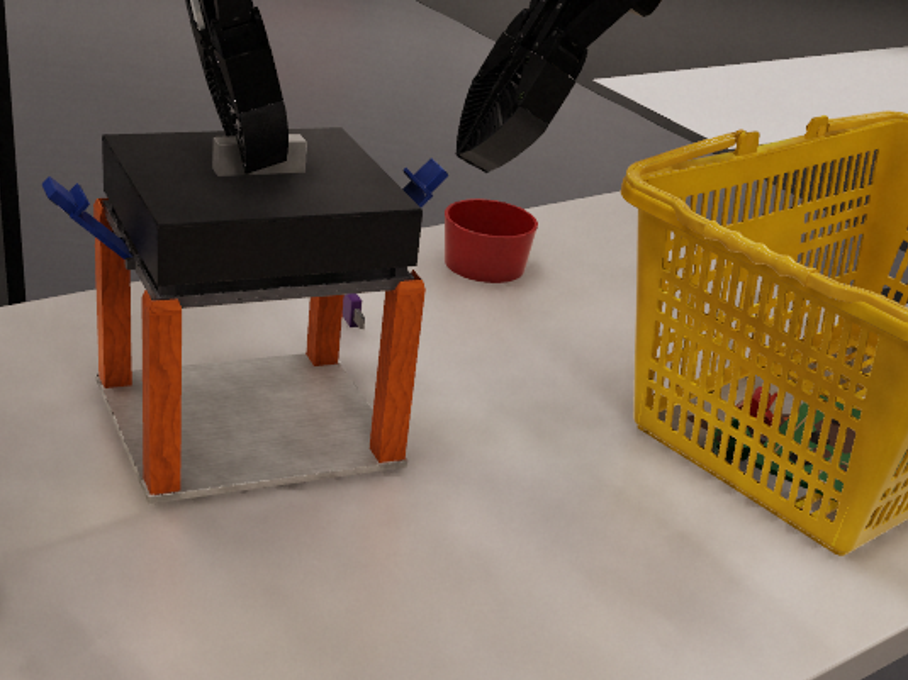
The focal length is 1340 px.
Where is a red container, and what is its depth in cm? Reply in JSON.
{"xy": [508, 229], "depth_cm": 117.3}
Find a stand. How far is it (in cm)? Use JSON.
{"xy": [189, 445], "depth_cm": 85.8}
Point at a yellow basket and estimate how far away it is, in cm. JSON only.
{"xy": [898, 341], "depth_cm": 75.2}
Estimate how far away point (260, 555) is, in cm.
78.6
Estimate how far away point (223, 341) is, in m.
0.989
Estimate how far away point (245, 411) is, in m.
0.900
